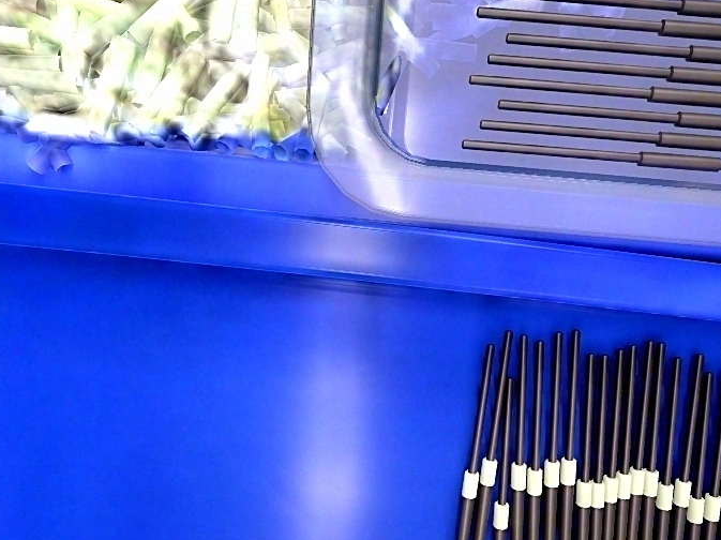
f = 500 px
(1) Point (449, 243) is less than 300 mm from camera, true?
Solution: Yes
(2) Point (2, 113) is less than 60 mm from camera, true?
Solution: No
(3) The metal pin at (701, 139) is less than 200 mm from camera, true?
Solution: Yes
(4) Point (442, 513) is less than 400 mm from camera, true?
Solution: Yes
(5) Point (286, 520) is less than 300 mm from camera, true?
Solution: Yes
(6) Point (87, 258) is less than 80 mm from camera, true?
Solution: No
